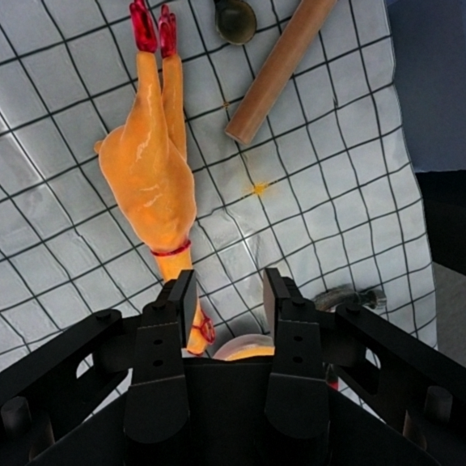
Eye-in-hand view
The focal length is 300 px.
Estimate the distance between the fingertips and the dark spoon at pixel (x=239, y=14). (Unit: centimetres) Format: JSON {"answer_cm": 25}
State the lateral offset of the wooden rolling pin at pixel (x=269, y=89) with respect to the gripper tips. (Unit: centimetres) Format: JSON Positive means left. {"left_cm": -4}
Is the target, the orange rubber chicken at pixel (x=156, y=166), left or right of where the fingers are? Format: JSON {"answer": "left"}
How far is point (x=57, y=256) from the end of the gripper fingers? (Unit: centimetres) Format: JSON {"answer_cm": 22}
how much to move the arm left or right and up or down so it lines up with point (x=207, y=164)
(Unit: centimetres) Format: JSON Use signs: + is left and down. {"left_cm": 2, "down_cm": -6}
